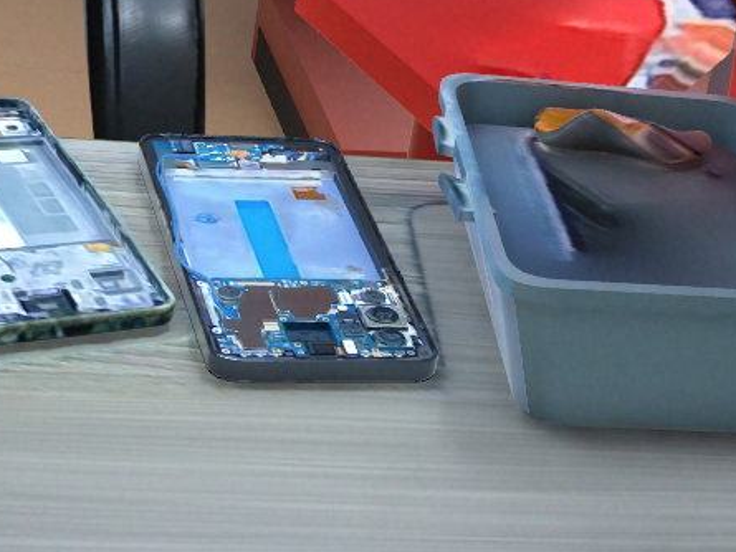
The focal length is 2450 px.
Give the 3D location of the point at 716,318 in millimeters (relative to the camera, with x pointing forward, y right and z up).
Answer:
(750, 107, -13)

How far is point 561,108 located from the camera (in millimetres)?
872

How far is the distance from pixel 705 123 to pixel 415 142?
1.269 m

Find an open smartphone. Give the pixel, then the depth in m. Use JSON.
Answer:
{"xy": [338, 270], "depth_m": 0.822}

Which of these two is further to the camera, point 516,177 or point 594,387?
point 516,177

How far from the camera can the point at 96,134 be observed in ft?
3.775

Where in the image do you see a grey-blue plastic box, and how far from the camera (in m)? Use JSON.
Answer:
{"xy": [581, 296], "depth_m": 0.736}

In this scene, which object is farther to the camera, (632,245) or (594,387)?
(632,245)

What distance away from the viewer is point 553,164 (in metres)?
0.849

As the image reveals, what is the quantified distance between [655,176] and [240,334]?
174 millimetres

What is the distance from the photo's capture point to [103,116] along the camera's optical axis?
3.774 ft

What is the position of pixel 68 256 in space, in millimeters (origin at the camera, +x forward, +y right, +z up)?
(801, -97, 6)

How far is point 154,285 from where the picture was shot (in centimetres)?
79.1

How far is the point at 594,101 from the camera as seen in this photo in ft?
2.865

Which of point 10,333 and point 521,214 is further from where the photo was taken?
point 521,214

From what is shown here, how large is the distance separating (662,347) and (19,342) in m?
0.198

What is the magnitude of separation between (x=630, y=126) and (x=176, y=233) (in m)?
0.166

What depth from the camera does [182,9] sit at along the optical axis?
1.174m

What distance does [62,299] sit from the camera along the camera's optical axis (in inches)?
30.69
